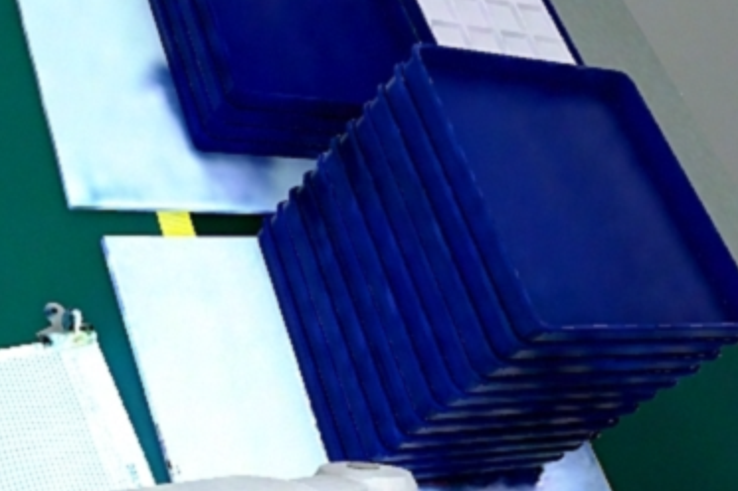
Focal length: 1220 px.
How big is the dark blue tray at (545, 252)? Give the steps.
Actual span ≈ 42.1 cm
Edge pixels: (296, 360), (671, 148)
Apparent span = √((671 - 296)² + (360 - 148)²) = 431 px
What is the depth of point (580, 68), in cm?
120.6
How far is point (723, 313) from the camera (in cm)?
110.9
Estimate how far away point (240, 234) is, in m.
1.301
